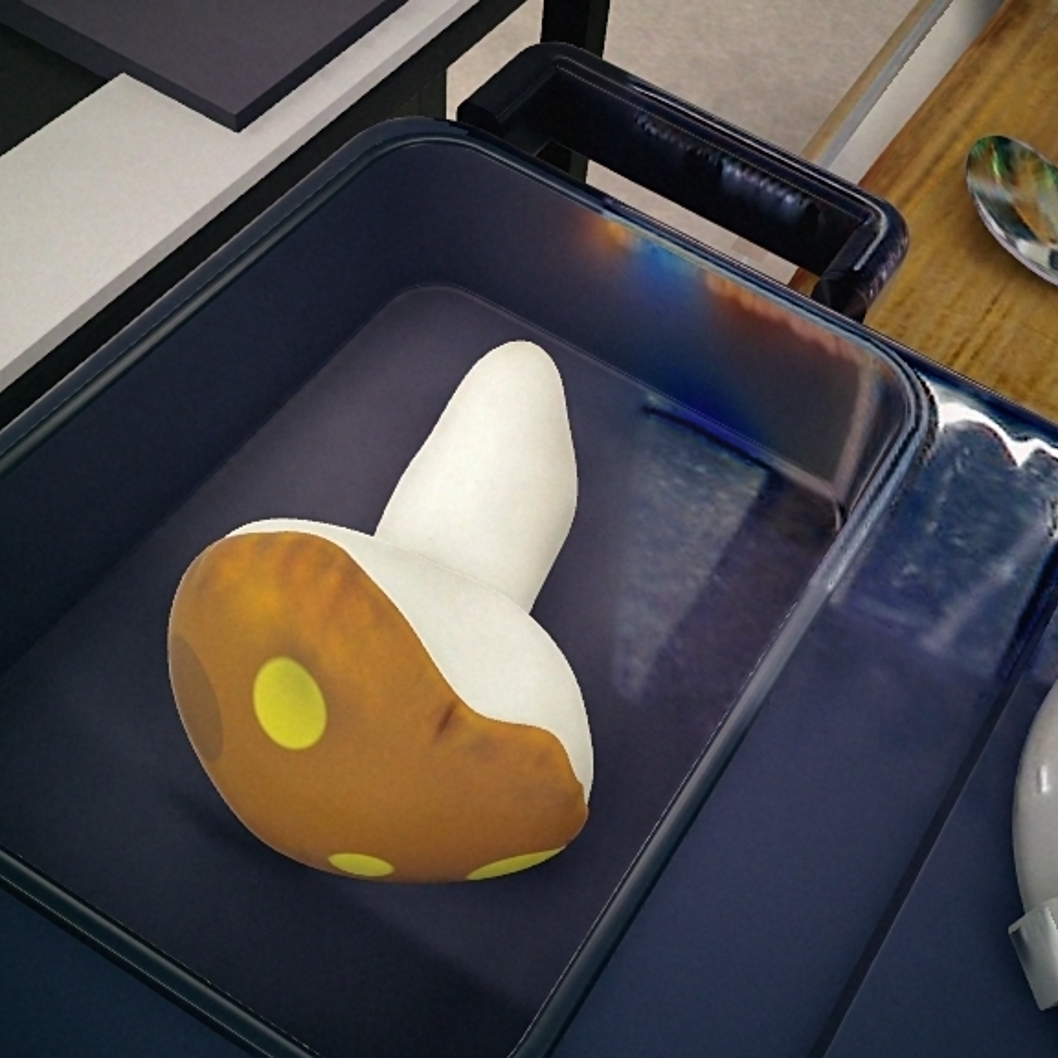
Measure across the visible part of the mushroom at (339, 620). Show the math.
Real span ~ 4.3 cm
Edge pixels: (169, 630), (530, 609)
Span in pixels = sqrt((530 - 169)**2 + (630 - 609)**2) = 362 px
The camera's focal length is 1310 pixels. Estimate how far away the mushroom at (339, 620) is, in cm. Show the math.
Distance = focal length * real span / span in pixels = 1310 * 4.3 / 362 = 15.6 cm
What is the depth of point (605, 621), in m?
0.21
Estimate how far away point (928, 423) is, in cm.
19.6
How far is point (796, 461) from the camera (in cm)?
22.7
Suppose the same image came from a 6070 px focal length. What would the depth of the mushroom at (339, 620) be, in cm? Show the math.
Distance = focal length * real span / span in pixels = 6070 * 4.3 / 362 = 72.1 cm
